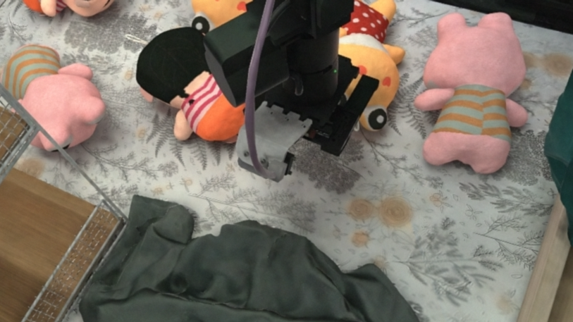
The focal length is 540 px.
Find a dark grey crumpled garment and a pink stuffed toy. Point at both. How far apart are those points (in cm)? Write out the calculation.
Dark grey crumpled garment: pixel (156, 296), depth ≈ 61.8 cm
Pink stuffed toy: pixel (469, 56), depth ≈ 63.9 cm
Gap in the image plane ≈ 46.1 cm
Depth gap = 63.9 - 61.8 = 2.1 cm
Straight-line distance = sqrt(gap in the image plane^2 + depth gap^2) = sqrt(46.1^2 + 2.1^2) = 46.1 cm
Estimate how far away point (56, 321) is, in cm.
64.8
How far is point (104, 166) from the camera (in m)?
0.750
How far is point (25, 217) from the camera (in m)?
0.716
